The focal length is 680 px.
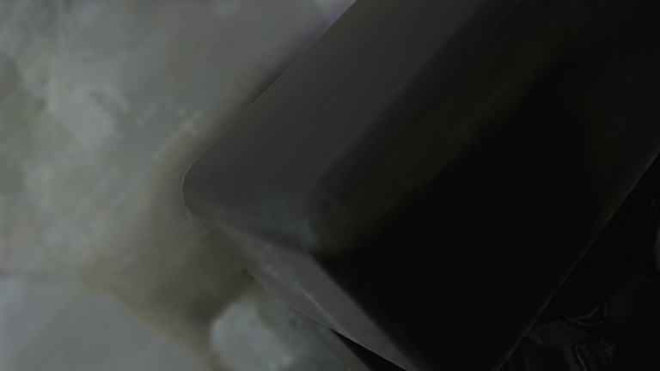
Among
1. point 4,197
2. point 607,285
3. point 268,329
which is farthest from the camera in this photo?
point 268,329

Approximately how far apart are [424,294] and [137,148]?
0.238m

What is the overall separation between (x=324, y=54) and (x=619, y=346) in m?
0.194

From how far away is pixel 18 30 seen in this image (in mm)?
374

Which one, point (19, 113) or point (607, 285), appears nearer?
point (607, 285)

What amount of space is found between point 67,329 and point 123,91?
5.60 inches

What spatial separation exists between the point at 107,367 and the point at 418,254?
25.8 centimetres

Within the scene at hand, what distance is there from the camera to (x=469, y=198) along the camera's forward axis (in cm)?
23.3

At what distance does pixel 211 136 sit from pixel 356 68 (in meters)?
0.158

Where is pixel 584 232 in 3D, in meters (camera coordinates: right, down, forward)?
(0.097, 0.018, 0.260)

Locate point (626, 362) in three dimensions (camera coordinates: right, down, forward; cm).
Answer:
(12.3, 7.3, 28.2)

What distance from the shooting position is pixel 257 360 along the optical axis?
1.479 ft

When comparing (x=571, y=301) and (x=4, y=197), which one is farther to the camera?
(x=4, y=197)

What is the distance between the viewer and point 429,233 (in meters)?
0.226

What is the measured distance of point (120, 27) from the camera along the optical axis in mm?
398

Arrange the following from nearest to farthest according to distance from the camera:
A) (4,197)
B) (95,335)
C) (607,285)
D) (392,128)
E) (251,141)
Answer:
(392,128)
(607,285)
(251,141)
(4,197)
(95,335)

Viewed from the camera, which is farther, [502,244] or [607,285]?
[607,285]

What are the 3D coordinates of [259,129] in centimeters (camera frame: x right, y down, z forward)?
(-3.4, -2.7, 32.5)

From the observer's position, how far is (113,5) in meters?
0.395

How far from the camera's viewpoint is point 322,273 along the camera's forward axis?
23.4 cm

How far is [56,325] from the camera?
392mm

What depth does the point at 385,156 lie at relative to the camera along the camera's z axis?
223mm

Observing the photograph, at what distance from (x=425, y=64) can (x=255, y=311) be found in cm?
25.5
